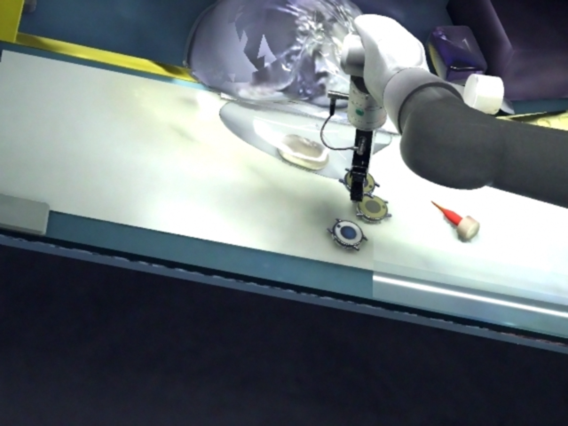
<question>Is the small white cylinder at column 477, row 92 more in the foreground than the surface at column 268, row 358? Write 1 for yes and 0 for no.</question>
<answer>1</answer>
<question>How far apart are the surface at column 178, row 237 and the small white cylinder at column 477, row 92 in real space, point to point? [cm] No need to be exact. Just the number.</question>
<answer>58</answer>
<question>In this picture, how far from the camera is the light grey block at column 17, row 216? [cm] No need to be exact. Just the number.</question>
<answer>259</answer>
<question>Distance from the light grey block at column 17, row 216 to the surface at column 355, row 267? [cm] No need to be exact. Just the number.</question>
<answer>50</answer>
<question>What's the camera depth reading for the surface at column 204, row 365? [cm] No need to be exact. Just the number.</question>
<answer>346</answer>
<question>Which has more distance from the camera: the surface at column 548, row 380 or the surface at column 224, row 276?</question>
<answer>surface at column 548, row 380</answer>
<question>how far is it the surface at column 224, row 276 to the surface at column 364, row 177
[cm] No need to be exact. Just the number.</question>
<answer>25</answer>
